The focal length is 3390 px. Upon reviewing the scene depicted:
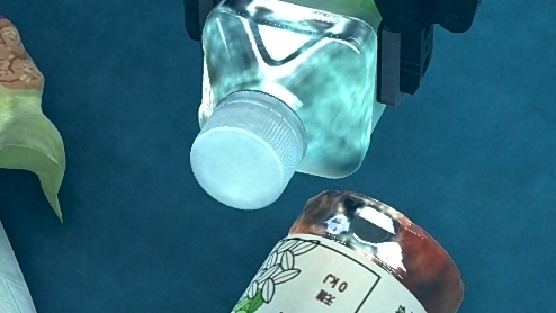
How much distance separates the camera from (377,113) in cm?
113.5

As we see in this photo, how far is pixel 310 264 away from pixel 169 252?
0.10m

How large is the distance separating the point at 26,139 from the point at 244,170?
0.586 feet

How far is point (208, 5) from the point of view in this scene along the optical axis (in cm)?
111.8

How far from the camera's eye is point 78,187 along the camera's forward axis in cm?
129.1

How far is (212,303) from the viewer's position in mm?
1260

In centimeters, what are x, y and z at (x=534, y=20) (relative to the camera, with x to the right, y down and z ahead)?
(9.9, -5.3, 131.0)

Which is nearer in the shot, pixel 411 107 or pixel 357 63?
pixel 357 63

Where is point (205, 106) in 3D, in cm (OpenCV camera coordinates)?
(-2.4, -1.7, 112.1)

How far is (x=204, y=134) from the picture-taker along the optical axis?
1077 millimetres

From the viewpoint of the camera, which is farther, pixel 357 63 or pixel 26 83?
pixel 26 83

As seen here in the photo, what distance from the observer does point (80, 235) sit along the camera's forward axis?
1.28 m

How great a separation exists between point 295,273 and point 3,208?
150mm

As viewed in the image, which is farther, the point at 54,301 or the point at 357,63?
the point at 54,301

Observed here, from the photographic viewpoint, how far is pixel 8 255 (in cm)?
126.7

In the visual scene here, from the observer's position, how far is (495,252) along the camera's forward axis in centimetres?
126.0

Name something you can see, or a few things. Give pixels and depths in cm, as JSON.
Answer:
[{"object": "tea drink bottle", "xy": [301, 309], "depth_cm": 118.0}]

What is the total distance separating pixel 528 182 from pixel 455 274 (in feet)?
0.27
